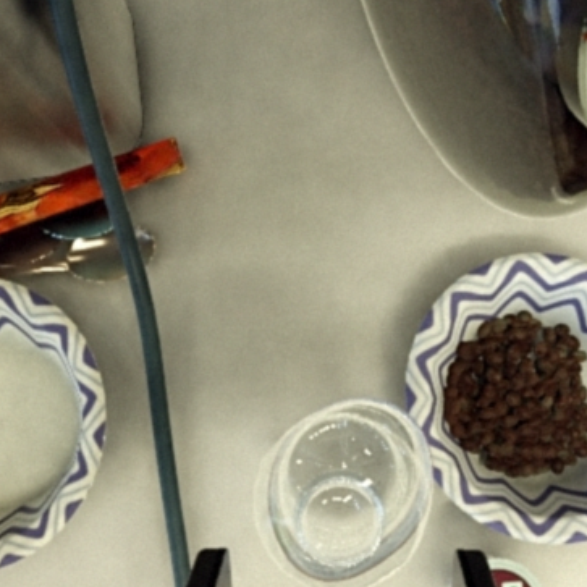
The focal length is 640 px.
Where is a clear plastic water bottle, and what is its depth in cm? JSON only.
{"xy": [312, 490], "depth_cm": 18.0}
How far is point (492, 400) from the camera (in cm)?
36.0
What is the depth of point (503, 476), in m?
0.364
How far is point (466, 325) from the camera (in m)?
0.355
